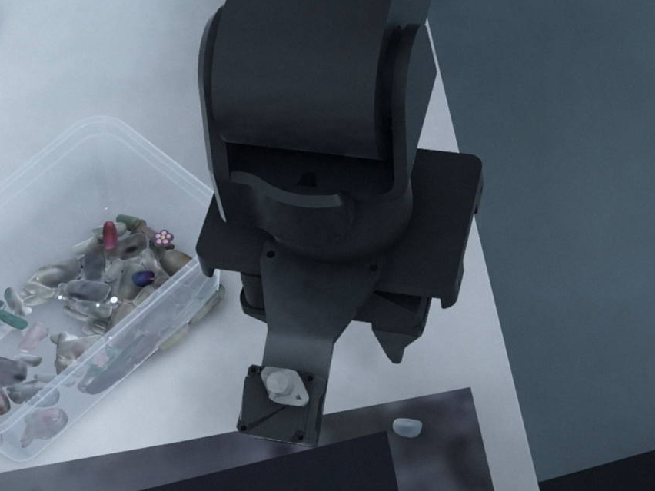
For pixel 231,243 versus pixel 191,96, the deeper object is pixel 191,96.
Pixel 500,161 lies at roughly 1.83 meters from the camera.
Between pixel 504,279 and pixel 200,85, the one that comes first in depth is pixel 200,85.
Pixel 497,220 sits 1.79 meters from the camera.
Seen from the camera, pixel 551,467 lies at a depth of 1.63 meters.
